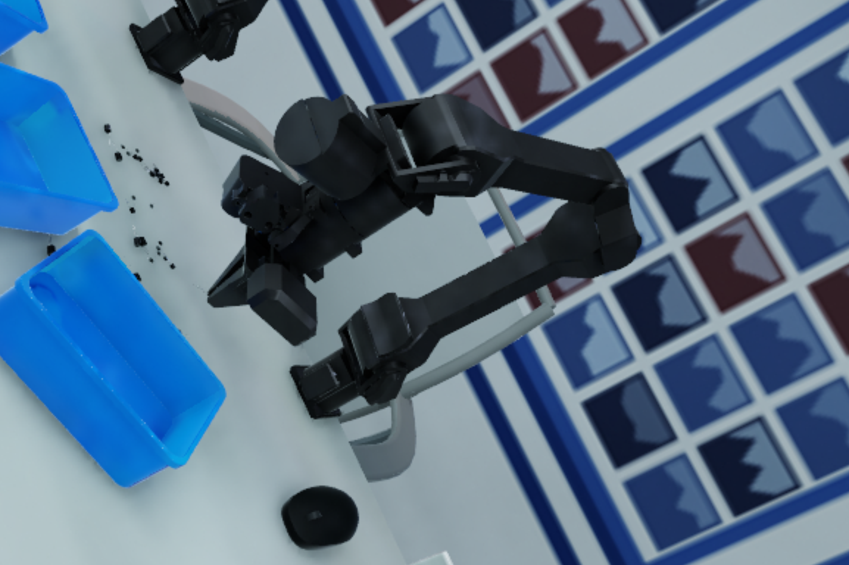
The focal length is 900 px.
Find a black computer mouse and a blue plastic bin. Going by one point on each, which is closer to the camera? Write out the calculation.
Black computer mouse: pixel (309, 517), depth ~ 82.7 cm
Blue plastic bin: pixel (93, 331), depth ~ 71.5 cm
Compare the depths: 71.5 < 82.7
Closer: blue plastic bin
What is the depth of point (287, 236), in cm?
72.9
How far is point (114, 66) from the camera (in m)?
0.98
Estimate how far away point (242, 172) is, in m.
0.71
